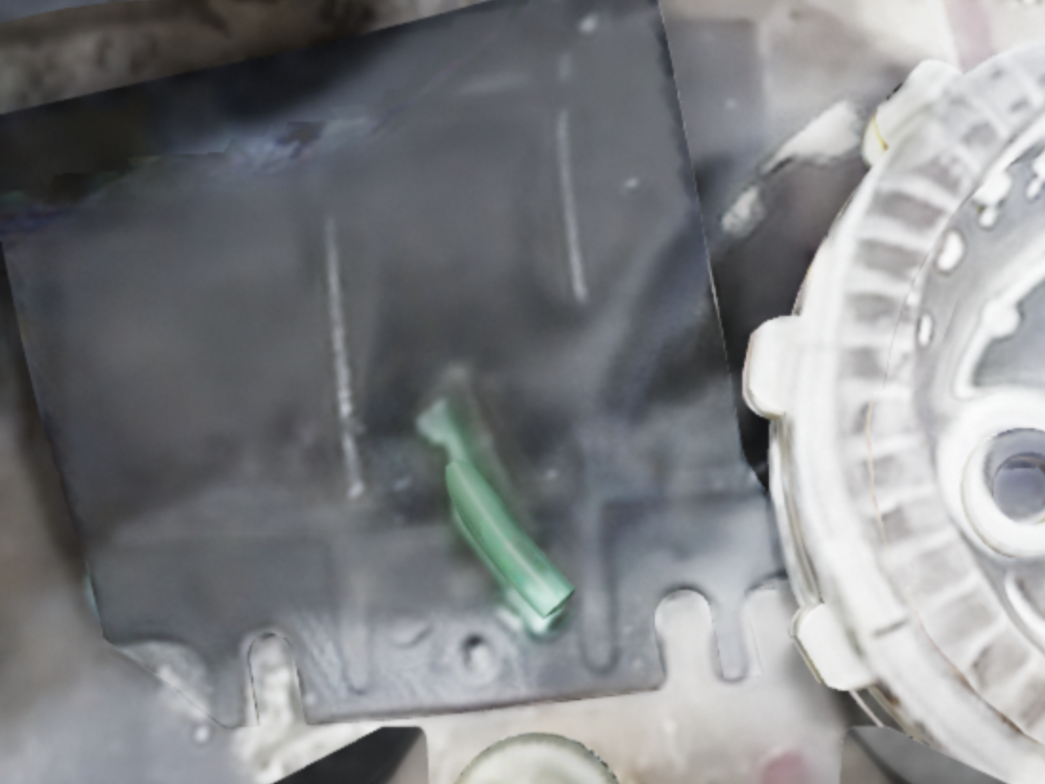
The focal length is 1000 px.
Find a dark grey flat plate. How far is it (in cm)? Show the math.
Pixel: (520, 303)
Opposite edges: (312, 46), (461, 713)
Size in pixels = sqrt((461 - 312)**2 + (713 - 46)**2) = 683 px
True size ~ 11.0 cm
Depth = focal length * true size / size in pixels = 1000 * 11.0 / 683 = 16.1 cm
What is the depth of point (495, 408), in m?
0.153
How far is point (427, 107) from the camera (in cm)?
16.1
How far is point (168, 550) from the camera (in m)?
0.156
